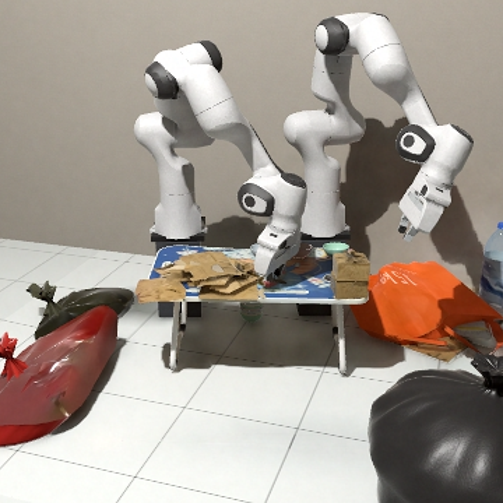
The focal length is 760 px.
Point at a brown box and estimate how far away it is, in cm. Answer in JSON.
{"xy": [340, 287], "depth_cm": 193.8}
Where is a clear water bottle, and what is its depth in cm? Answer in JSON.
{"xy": [493, 282], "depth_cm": 238.2}
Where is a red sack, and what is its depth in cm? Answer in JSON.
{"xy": [53, 362], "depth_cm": 198.8}
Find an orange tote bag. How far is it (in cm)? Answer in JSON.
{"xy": [436, 296], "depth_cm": 233.5}
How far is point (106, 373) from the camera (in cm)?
214.3
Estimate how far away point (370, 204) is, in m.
2.641
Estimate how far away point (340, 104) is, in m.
2.229
